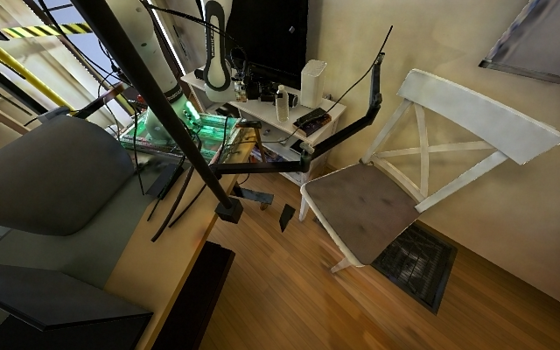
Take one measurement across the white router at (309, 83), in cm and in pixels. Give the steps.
Real size ≈ 12.4 cm
Opposite edges: (301, 82), (323, 85)
Apparent size = √((323 − 301)² + (85 − 82)²) = 22 px
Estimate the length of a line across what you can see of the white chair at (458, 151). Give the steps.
Real size ≈ 43.2 cm
Opposite edges: (427, 208), (489, 98)
Apparent size = √((489 − 427)² + (208 − 98)²) = 126 px
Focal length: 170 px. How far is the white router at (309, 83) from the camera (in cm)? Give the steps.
Distance from the camera = focal length × real size / apparent size = 170 × 12.4 / 22 = 95.8 cm
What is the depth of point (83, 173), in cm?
49.1
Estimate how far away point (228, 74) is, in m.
0.661
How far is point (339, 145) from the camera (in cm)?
128.2
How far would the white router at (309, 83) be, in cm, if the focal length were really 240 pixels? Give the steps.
Distance from the camera = focal length × real size / apparent size = 240 × 12.4 / 22 = 135.3 cm
